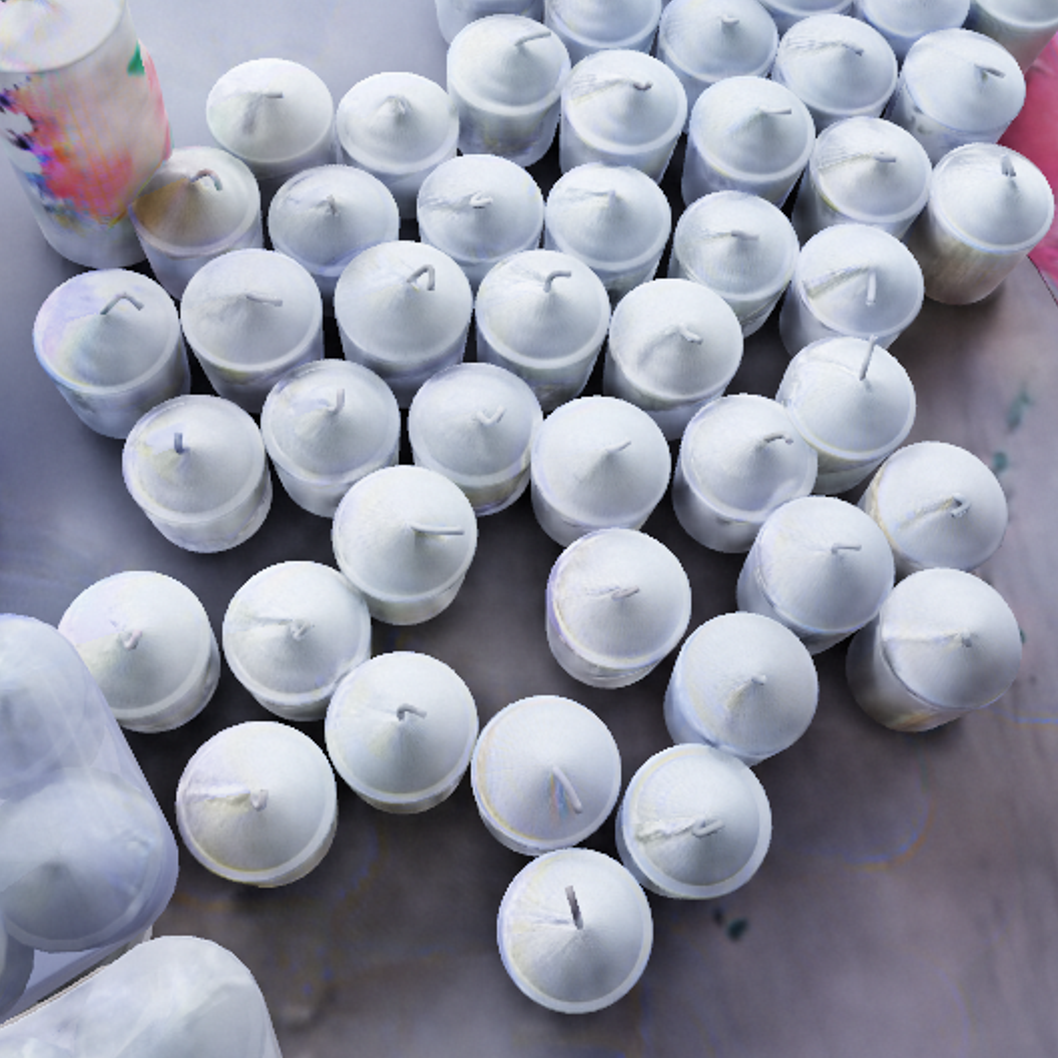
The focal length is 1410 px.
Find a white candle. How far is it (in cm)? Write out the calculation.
Position in the image: (131, 345)
Endpoints: (58, 387), (174, 305)
Size in pixels = sqrt((174 - 58)^2 + (387 - 305)^2) = 142 px
Real size ≈ 3.8 cm
Depth = focal length * real size / size in pixels = 1410 * 3.8 / 142 = 37.7 cm
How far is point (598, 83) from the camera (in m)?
0.425
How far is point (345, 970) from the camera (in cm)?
36.7
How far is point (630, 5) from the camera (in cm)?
44.2
